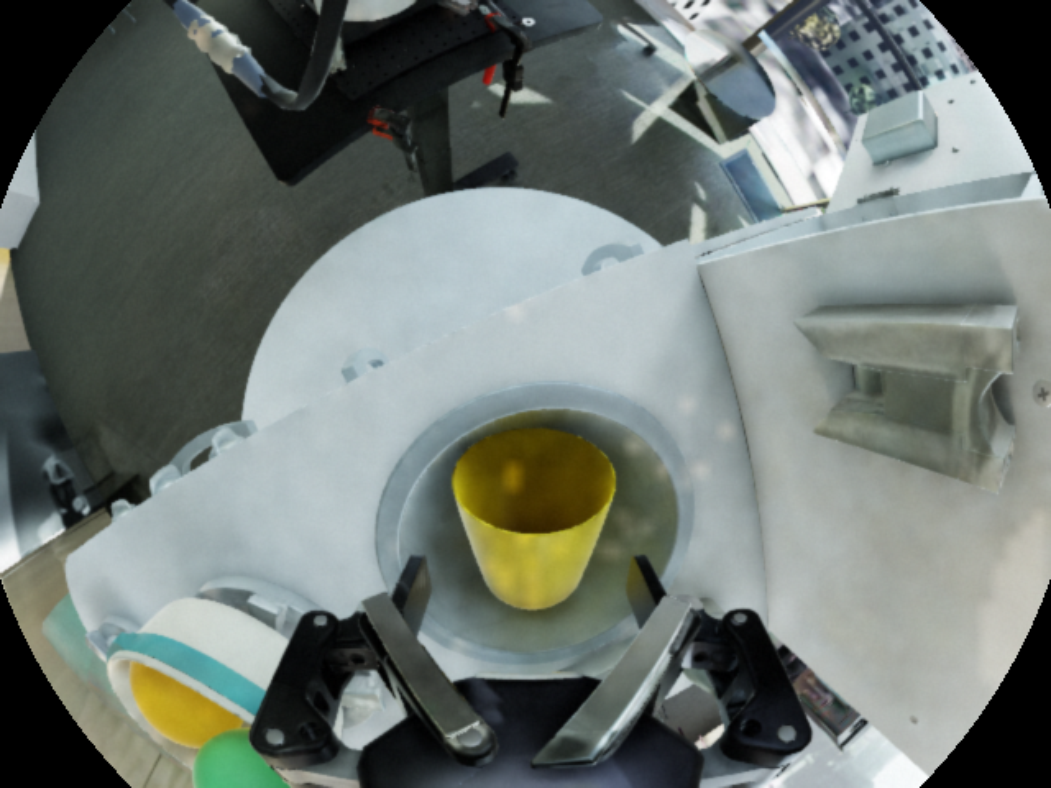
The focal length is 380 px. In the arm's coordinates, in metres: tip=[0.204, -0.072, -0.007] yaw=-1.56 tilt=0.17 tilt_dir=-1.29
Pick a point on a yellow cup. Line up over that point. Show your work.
Yellow cup: pixel (527, 521)
Where the gripper would land: (510, 501)
Error right in the picture: about 0.012 m
Error up in the picture: about -0.017 m
Picture right, in the arm's axes = (cos(yaw), sin(yaw)) = (cos(-1.56), sin(-1.56)) = (0.011, -1.000)
Picture up, in the arm's axes = (-sin(yaw), cos(yaw)) = (1.000, 0.011)
Move = error right * picture right + error up * picture up = 0.012 * (0.011, -1.000) + (-0.017) * (1.000, 0.011) = (-0.017, -0.012) m
New position = tip + move = (0.204, -0.072) + (-0.017, -0.012) = (0.187, -0.084) m
Length of the move = sqrt((-0.017)^2 + (-0.012)^2) = 0.021 m
Lined up already (within 0.02 m)? 0.021 >= 0.02, so no
